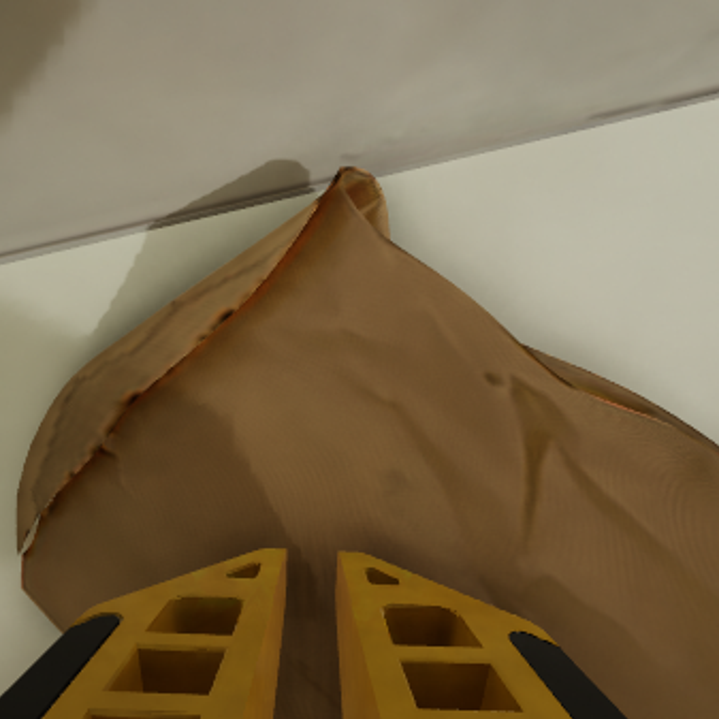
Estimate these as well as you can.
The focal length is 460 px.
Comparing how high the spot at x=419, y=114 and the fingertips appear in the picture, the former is higher.
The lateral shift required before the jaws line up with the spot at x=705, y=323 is 10 centimeters right.
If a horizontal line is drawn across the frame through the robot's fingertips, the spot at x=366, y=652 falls below it.
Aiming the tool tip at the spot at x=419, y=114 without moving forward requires 2 centimeters right and 9 centimeters up.
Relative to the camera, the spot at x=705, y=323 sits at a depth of 12 centimeters.
